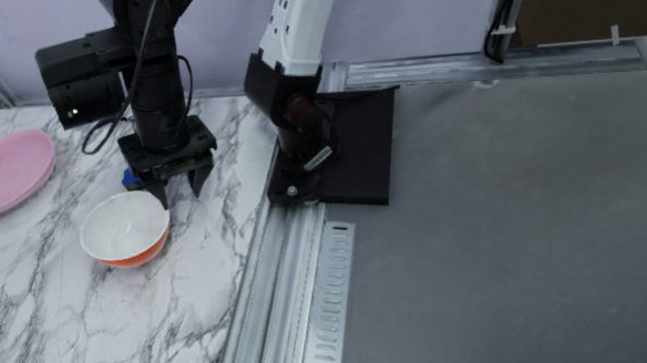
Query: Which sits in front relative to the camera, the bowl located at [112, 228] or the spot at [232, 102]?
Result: the bowl located at [112, 228]
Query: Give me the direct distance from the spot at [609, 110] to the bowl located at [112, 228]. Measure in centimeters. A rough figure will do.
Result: 67 centimetres
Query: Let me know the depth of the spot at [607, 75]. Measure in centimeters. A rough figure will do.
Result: 65 centimetres
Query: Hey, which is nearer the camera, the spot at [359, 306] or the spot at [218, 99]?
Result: the spot at [359, 306]
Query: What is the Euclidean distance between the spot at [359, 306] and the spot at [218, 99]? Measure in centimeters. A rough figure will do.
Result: 45 centimetres
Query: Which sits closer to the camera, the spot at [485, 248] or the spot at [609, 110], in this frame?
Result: the spot at [485, 248]
